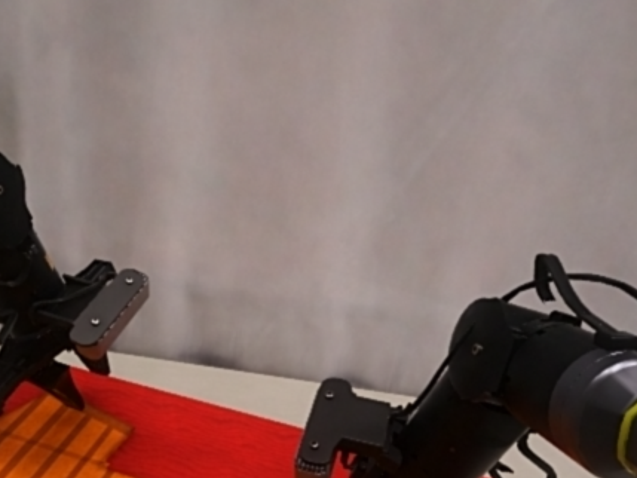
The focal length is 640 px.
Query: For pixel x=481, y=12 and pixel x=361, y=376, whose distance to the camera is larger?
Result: Pixel x=361, y=376.
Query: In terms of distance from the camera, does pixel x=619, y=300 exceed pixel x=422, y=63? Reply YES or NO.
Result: YES.
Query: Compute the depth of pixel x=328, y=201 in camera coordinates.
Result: 0.745 m.
